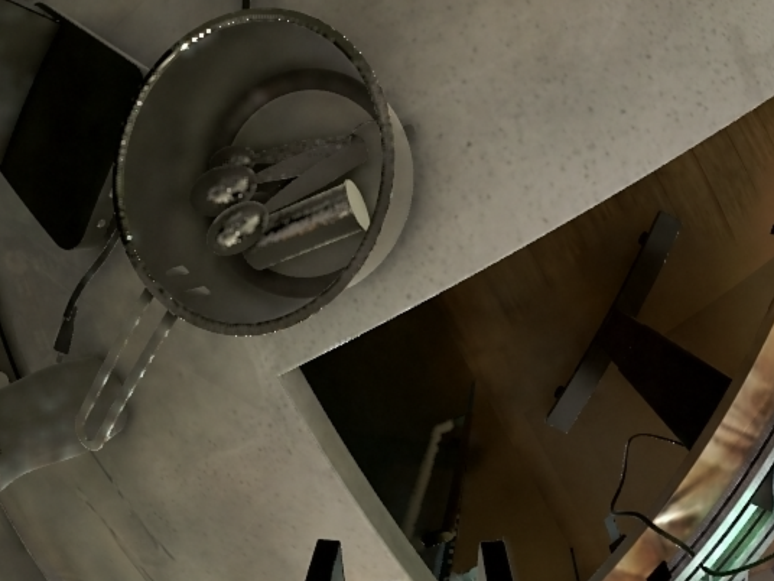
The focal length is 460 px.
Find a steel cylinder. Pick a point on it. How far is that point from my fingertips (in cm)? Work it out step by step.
Where the fingertips would meet: at (411, 559), depth ≈ 12.1 cm
Steel cylinder: at (342, 208), depth ≈ 27.4 cm
Forward = object depth − fingertip depth = 27.4 − 12.1 = 15.3 cm
Right of the fingertips ≈ -4.2 cm
Down from the fingertips ≈ -11.9 cm
Total distance = √(forward² + right² + down²) = √(15.3² + (-4.2)² + (-11.9)²) = 19.8 cm
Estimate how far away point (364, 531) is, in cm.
31.9
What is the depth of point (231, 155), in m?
0.297
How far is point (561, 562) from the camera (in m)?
0.840
